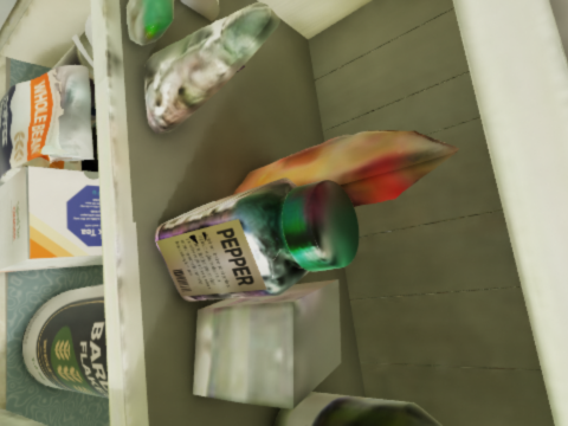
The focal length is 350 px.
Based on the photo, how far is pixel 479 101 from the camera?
0.10 meters

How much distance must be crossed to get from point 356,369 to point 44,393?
381mm

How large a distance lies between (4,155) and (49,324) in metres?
0.19

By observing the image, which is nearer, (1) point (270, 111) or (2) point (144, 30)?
(2) point (144, 30)

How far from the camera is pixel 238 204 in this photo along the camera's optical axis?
208 millimetres

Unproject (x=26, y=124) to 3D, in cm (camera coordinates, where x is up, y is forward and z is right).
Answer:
(9.2, 37.1, -26.9)

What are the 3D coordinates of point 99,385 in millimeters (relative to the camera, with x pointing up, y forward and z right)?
(-153, 315, -163)

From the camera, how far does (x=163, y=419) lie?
9.33 inches

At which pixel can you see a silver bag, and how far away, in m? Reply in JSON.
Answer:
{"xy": [166, 72], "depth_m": 0.255}

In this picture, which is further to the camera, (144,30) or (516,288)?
(516,288)

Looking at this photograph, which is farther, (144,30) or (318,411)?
(318,411)

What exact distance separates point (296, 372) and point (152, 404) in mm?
103

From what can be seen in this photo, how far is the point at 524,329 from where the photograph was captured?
34.2 cm

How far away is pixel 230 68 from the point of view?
231mm

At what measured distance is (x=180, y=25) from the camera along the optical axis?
1.075 feet

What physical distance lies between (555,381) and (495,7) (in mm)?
108

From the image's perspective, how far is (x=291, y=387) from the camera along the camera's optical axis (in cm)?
20.5

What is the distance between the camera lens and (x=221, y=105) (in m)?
0.35
